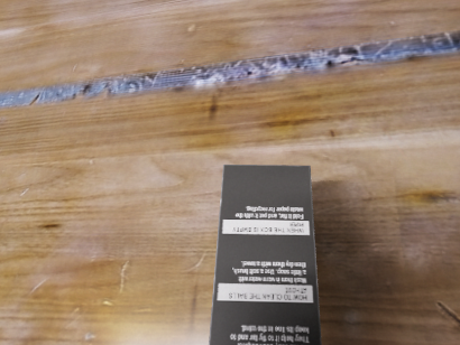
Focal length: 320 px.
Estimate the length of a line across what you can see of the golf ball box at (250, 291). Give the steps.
Real size ≈ 4.3 cm
Edge pixels: (213, 291), (318, 291)
Size in pixels = 318 - 213 = 105 px
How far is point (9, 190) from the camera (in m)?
0.291
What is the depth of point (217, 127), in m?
0.266
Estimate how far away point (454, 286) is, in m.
0.188
